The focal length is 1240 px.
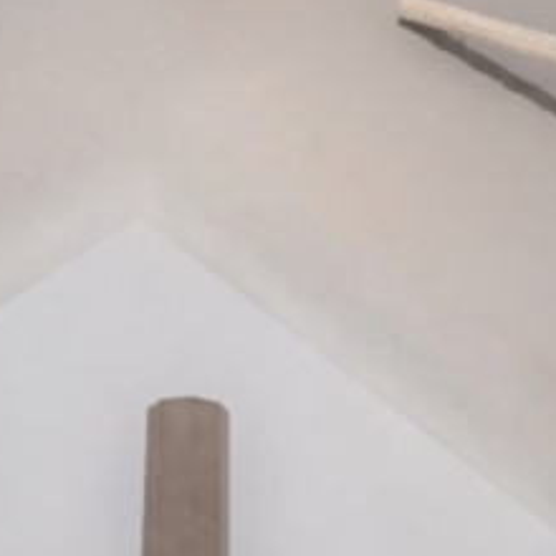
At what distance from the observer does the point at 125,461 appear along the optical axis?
0.448ft

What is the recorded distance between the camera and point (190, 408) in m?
0.105

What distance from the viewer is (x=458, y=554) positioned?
0.137m

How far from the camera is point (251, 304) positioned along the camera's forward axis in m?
0.154

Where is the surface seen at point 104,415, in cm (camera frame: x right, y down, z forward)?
(-2.0, 1.6, 14.0)

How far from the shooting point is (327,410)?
14.6cm

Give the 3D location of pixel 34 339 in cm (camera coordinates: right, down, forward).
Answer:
(-2.9, 0.7, 14.5)

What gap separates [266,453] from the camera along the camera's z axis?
0.461 feet

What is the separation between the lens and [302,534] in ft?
0.442

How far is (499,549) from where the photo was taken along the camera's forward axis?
138mm

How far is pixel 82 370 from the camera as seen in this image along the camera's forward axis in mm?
143
